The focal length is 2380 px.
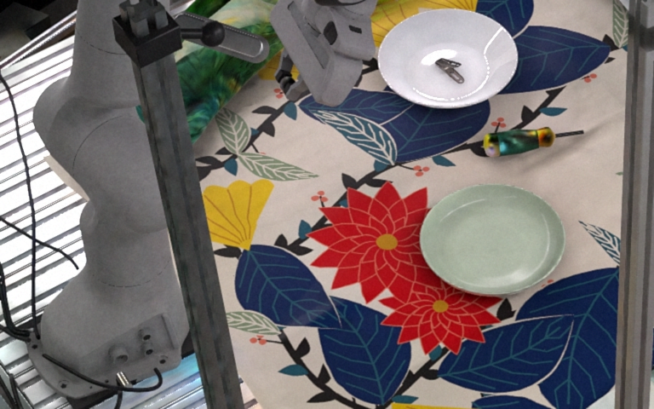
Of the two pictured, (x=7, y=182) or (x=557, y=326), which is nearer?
(x=557, y=326)

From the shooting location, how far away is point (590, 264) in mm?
3222

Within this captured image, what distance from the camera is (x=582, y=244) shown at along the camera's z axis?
3247 mm

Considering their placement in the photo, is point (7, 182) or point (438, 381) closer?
point (438, 381)

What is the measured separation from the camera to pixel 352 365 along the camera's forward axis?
3.131m

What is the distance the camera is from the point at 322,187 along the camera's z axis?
3.341 metres

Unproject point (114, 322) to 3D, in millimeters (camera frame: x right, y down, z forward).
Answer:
(-274, 152, 3074)

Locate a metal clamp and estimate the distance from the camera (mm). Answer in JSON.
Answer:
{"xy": [444, 66], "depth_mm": 3457}

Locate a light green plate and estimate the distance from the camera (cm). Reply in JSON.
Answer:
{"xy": [484, 219], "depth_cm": 327.8}

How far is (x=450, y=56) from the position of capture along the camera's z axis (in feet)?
11.455

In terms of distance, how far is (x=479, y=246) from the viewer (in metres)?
3.249

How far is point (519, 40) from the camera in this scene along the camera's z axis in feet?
11.533

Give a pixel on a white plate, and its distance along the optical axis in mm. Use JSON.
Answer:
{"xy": [431, 42], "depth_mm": 3510}

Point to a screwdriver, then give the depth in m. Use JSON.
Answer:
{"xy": [496, 146], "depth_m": 3.338}

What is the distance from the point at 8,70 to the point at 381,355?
0.780m

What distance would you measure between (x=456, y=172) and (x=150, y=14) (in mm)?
1369

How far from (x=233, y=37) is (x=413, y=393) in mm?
1086

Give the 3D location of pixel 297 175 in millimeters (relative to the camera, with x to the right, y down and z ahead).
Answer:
(-41, -41, 3360)

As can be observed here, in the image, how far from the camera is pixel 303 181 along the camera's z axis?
3.351 m

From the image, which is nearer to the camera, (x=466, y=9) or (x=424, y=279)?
(x=424, y=279)

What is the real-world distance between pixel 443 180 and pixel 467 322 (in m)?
0.257
